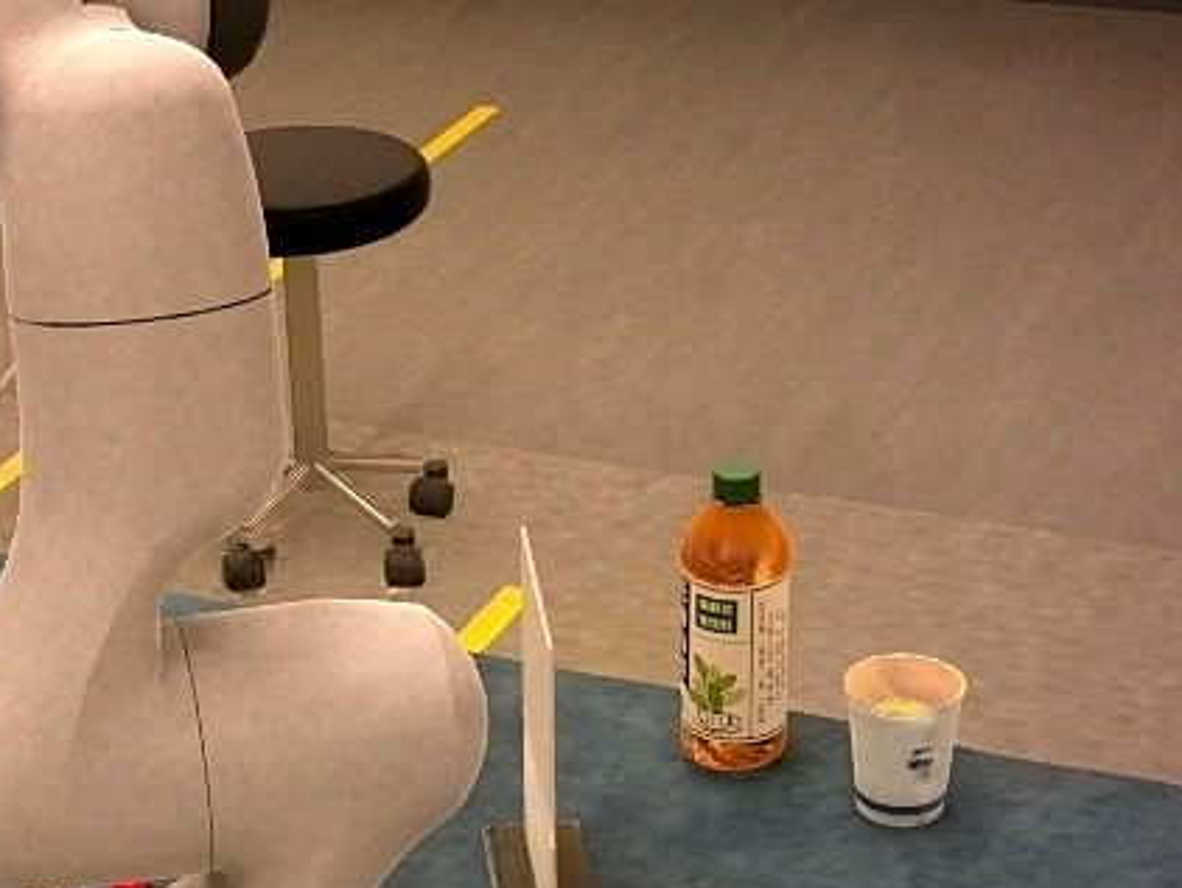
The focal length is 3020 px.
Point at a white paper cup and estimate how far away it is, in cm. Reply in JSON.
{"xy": [900, 771], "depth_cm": 182.7}
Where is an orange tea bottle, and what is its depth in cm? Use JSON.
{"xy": [752, 654], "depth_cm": 187.3}
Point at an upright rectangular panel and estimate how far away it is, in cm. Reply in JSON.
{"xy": [536, 878], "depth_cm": 181.0}
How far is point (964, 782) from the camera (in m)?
1.890
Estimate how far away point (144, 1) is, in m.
1.255
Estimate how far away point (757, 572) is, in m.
1.846
